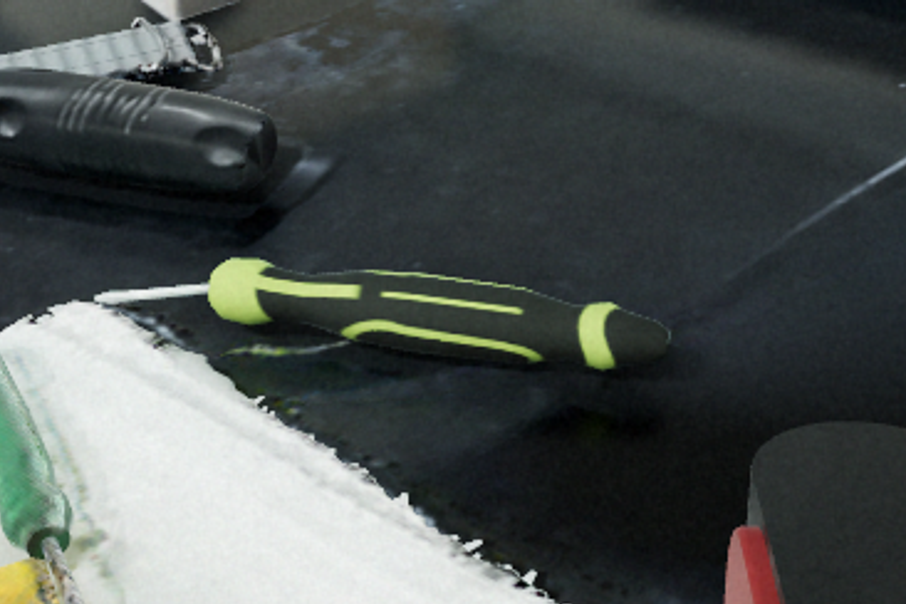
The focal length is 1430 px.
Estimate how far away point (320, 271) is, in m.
0.303
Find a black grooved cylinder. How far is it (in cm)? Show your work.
Pixel: (18, 102)
Opposite edges: (105, 180), (122, 79)
Size in the image = √((122 − 105)² + (180 − 79)²) = 102 px
Physical size ≈ 2.4 cm
Depth = focal length × physical size / size in the image = 1430 × 2.4 / 102 = 33.6 cm
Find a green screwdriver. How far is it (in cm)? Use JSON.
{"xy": [8, 466], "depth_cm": 23.5}
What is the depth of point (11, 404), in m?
0.248
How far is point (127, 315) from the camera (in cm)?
29.5
